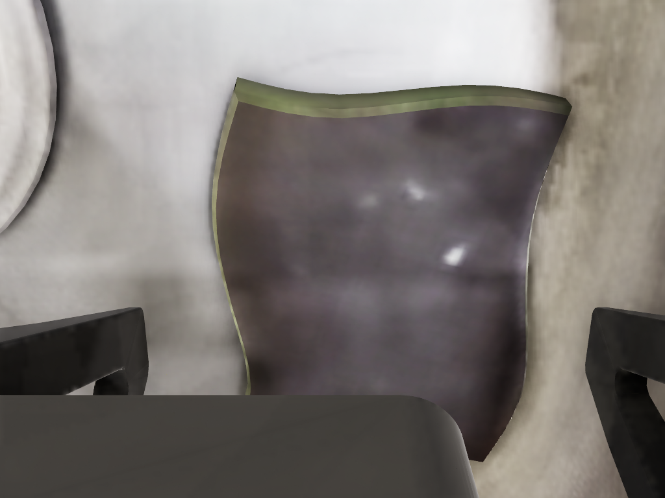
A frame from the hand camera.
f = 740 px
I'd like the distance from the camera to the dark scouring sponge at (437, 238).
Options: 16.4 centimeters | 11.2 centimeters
16.4 centimeters
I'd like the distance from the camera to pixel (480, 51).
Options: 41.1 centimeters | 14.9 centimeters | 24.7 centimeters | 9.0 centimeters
14.9 centimeters
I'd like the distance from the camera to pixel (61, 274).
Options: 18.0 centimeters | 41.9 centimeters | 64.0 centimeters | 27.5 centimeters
18.0 centimeters
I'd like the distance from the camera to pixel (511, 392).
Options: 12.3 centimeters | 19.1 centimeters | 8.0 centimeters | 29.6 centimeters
19.1 centimeters
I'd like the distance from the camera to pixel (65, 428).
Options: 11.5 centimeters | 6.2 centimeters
6.2 centimeters
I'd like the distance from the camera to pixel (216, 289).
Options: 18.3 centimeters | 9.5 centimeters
18.3 centimeters
